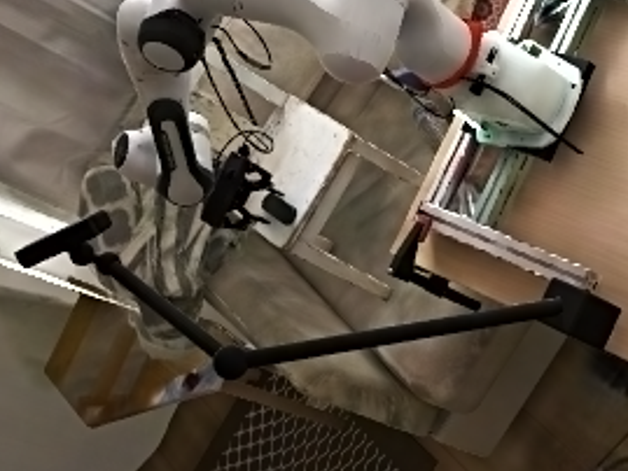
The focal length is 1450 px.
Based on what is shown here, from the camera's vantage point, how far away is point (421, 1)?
2156 millimetres

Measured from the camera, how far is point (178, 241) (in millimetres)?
3083

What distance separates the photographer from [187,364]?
3147 millimetres

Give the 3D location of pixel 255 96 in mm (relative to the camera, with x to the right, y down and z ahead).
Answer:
(-123, -296, 3119)

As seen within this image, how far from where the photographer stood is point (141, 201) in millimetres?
3122

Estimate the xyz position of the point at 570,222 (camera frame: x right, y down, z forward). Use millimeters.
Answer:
(399, -20, 2235)

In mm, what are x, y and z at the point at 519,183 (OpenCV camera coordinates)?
(331, -85, 2329)

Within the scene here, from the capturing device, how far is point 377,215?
3128mm

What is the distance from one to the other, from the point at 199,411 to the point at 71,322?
0.578m

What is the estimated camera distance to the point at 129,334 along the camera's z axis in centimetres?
333.8

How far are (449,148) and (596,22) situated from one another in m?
0.342

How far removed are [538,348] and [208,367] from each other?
0.691m

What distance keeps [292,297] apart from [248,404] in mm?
803

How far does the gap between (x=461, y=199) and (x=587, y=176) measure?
25.1 cm

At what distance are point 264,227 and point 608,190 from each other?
89.1 centimetres

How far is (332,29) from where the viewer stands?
209.8cm

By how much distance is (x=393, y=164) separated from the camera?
2.878 meters

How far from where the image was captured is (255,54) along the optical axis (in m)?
3.093
